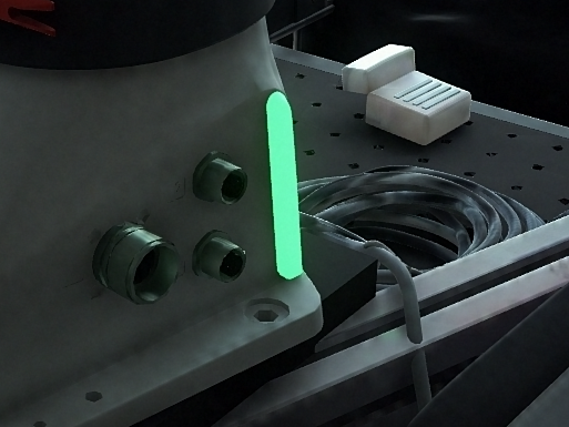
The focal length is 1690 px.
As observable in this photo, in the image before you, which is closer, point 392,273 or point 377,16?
point 392,273

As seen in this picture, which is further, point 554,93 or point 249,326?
point 554,93

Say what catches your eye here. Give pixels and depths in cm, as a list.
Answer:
- grey cable coil (425,184): 76.3 cm

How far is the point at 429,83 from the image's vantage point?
0.880m

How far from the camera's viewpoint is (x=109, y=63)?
538 millimetres

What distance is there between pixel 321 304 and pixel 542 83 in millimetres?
390

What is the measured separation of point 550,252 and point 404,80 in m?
0.212

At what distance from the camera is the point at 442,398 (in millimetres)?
557

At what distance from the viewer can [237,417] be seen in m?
0.585

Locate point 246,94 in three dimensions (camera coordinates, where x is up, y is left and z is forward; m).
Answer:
(0.040, 0.013, 0.571)

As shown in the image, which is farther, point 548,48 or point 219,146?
point 548,48

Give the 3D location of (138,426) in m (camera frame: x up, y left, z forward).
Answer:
(-0.069, 0.048, 0.550)

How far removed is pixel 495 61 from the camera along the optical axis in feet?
3.180

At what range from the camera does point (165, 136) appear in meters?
0.551

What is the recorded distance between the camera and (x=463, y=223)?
0.784 m

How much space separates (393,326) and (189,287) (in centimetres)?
10.6

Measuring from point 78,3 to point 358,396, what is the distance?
0.181m

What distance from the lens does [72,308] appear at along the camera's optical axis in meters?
0.544
